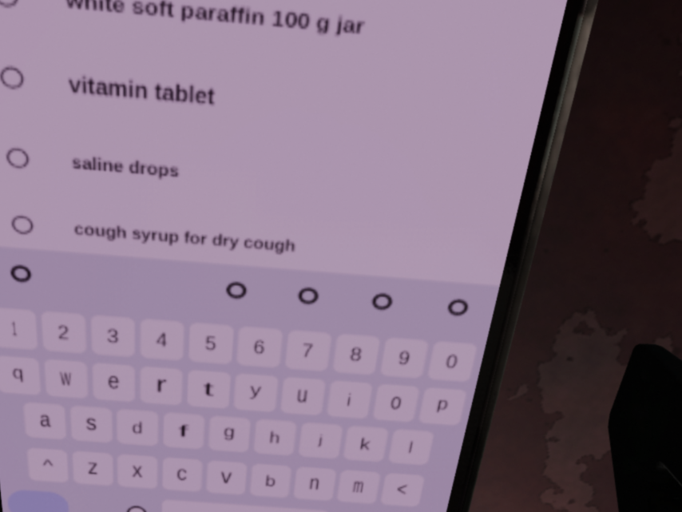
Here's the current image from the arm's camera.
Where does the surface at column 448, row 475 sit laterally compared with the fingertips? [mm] 27 millimetres to the right
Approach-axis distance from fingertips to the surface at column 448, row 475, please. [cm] About 1.0 centimetres
